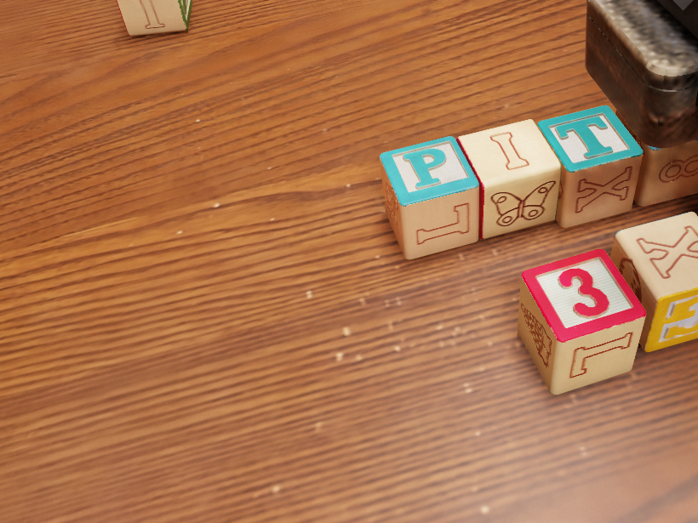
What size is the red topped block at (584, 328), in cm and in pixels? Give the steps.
Real span ≈ 4.2 cm
Endpoints: (561, 259), (601, 380)
Span in pixels = √((601 - 561)² + (380 - 259)²) = 127 px
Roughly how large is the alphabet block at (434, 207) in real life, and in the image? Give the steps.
Real span ≈ 4.1 cm
Endpoints: (418, 143), (445, 250)
Span in pixels = √((445 - 418)² + (250 - 143)²) = 110 px
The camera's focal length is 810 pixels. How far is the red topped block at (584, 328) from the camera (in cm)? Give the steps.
Depth = focal length × real span / span in pixels = 810 × 4.2 / 127 = 26.8 cm
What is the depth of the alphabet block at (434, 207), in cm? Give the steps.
Depth = focal length × real span / span in pixels = 810 × 4.1 / 110 = 30.2 cm
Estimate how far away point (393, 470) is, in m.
0.251
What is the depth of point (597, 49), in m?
0.202
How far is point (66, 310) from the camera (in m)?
0.303
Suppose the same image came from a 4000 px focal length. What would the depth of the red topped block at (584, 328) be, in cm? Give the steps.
Depth = focal length × real span / span in pixels = 4000 × 4.2 / 127 = 132.3 cm
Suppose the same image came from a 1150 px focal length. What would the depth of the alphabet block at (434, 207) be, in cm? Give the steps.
Depth = focal length × real span / span in pixels = 1150 × 4.1 / 110 = 42.9 cm
